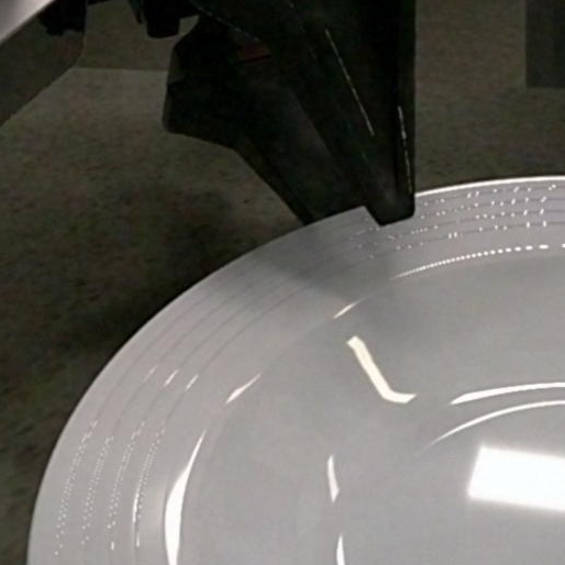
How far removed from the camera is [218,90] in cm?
33.9

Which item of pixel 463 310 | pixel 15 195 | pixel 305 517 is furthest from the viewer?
pixel 15 195

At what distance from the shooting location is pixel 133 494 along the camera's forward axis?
0.240 m

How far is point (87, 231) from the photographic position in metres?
0.404

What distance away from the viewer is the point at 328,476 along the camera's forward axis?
27.1 centimetres

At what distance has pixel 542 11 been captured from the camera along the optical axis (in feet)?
2.710

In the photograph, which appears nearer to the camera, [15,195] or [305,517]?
[305,517]

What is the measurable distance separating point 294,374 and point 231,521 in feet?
0.154

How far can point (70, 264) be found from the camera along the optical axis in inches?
15.19

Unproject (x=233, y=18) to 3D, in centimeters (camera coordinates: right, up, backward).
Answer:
(-1.2, 6.7, -28.7)

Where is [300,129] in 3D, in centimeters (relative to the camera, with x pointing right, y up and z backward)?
(0.5, 4.5, -33.5)

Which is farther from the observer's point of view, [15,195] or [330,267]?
[15,195]

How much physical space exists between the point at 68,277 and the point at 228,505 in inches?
5.96

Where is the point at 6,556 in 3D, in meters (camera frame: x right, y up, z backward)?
(-0.063, -0.063, -0.276)

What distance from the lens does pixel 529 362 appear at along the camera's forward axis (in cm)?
29.7

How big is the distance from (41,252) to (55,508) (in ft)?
0.573

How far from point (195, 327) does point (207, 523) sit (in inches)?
2.34

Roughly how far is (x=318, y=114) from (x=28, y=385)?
0.116 metres

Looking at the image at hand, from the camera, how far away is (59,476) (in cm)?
24.1

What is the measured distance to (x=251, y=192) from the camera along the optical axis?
41.5cm

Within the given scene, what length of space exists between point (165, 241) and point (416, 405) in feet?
0.437

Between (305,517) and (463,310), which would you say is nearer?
(305,517)

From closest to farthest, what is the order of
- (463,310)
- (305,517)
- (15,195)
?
(305,517), (463,310), (15,195)
